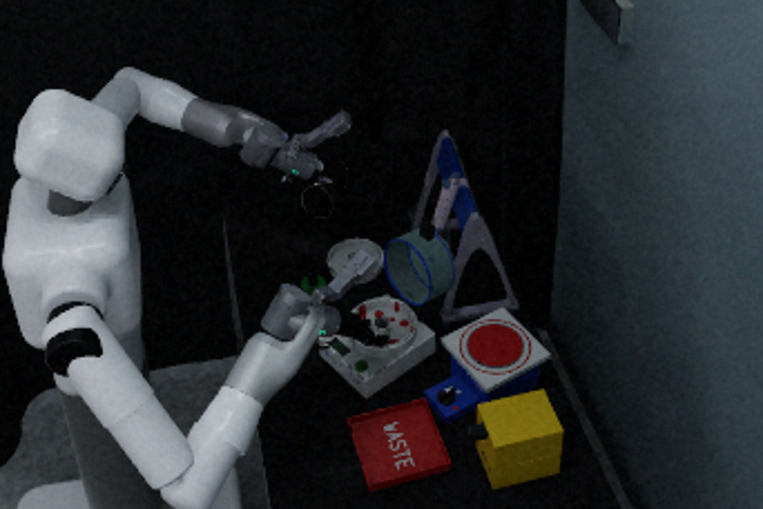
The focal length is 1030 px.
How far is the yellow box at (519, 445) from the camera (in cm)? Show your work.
Real span: about 15.2 cm
Opposite edges: (508, 397), (527, 479)
Span in pixels = sqrt((527 - 508)^2 + (479 - 397)^2) = 84 px
Depth = focal length * real span / span in pixels = 1030 * 15.2 / 84 = 186.4 cm
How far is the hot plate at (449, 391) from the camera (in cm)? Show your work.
Real span: about 23.9 cm
Opposite edges: (424, 394), (535, 339)
Span in pixels = sqrt((535 - 424)^2 + (394 - 339)^2) = 124 px
Depth = focal length * real span / span in pixels = 1030 * 23.9 / 124 = 198.5 cm
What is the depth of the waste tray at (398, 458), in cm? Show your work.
Real span: about 16.0 cm
Opposite edges: (357, 455), (439, 432)
Span in pixels = sqrt((439 - 357)^2 + (455 - 432)^2) = 85 px
Depth = focal length * real span / span in pixels = 1030 * 16.0 / 85 = 193.9 cm
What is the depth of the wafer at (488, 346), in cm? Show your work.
Real span: about 11.0 cm
Opposite edges: (466, 346), (523, 346)
Span in pixels = 523 - 466 = 57 px
Depth = focal length * real span / span in pixels = 1030 * 11.0 / 57 = 198.8 cm
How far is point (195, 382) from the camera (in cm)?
301.5
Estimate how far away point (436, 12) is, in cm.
241.3
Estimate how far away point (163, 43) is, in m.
2.33
